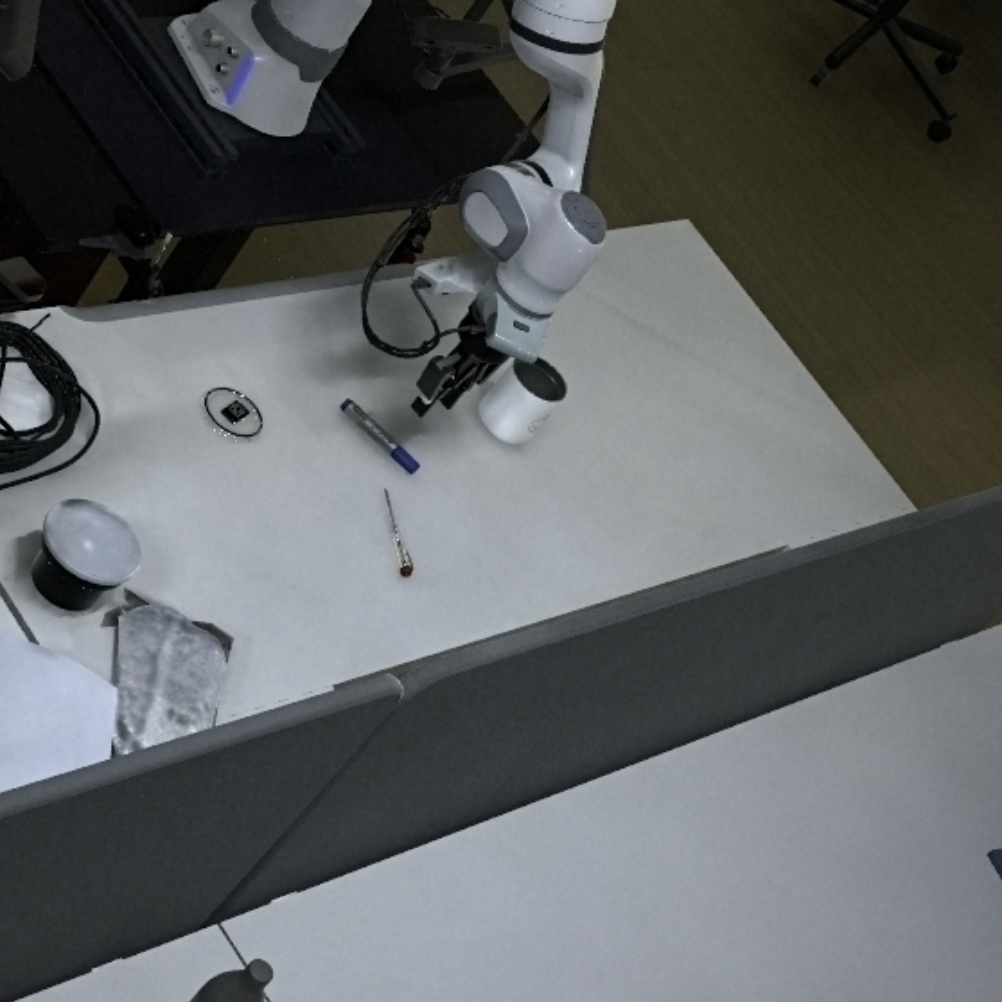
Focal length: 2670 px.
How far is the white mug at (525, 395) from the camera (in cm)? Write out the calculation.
True size ≈ 12.6 cm
Opposite edges: (492, 436), (551, 364)
Size in pixels = √((551 − 492)² + (436 − 364)²) = 93 px
Depth = focal length × true size / size in pixels = 2670 × 12.6 / 93 = 361.7 cm
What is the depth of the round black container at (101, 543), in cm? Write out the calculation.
True size ≈ 12.3 cm
Opposite edges: (73, 612), (102, 504)
Size in pixels = √((102 − 73)² + (612 − 504)²) = 112 px
Depth = focal length × true size / size in pixels = 2670 × 12.3 / 112 = 293.2 cm
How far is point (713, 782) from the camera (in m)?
3.322
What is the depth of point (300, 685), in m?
3.042
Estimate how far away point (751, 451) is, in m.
3.856
